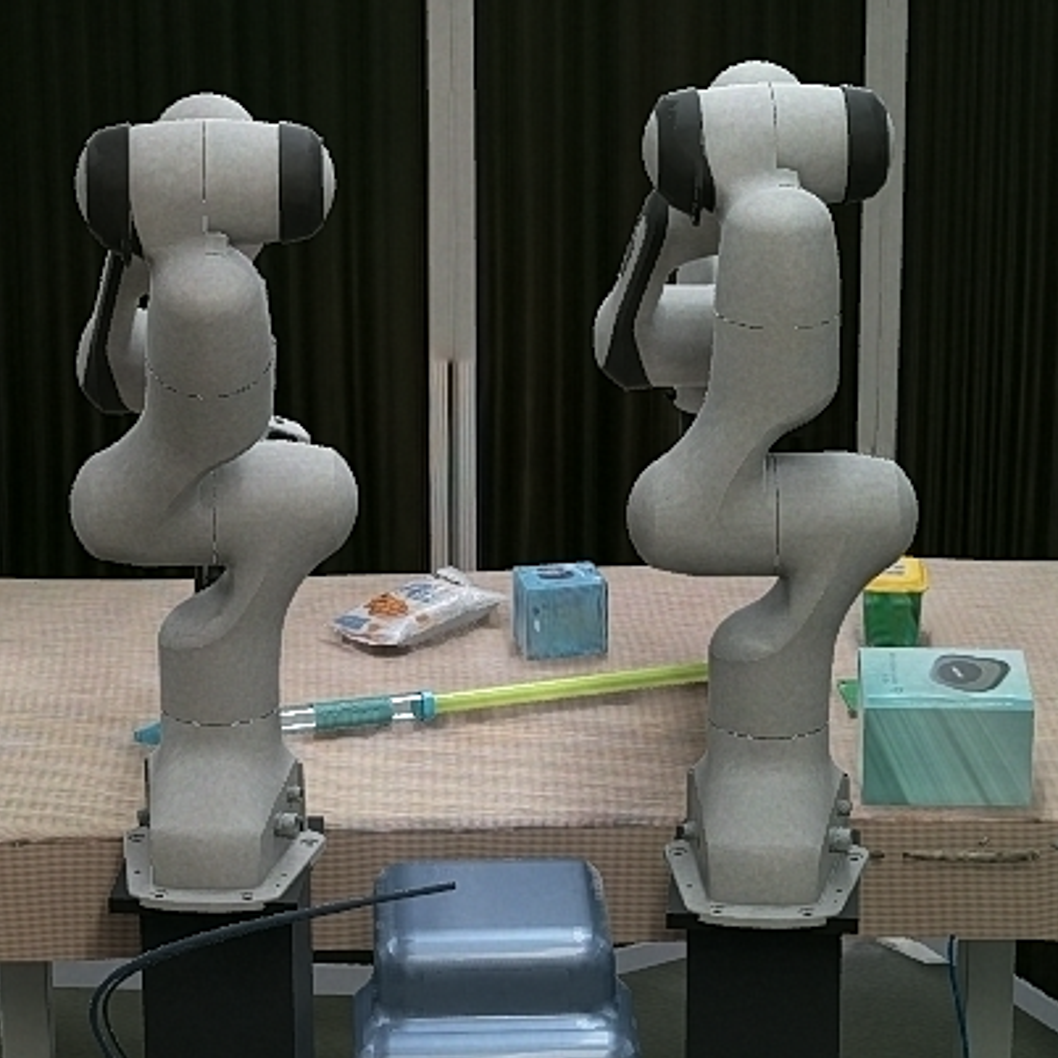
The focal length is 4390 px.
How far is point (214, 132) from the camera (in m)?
3.730
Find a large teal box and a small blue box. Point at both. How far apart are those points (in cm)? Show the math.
Large teal box: pixel (935, 746), depth ≈ 412.5 cm
Small blue box: pixel (543, 622), depth ≈ 451.7 cm
Difference across the image ≈ 37.9 cm
Depth difference = 451.7 − 412.5 = 39.2 cm
Total distance = √(difference across the image² + depth difference²) = √(37.9² + 39.2²) = 54.5 cm
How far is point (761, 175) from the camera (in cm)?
380.3
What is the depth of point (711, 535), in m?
3.852
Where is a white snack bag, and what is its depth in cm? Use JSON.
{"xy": [398, 609], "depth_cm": 458.6}
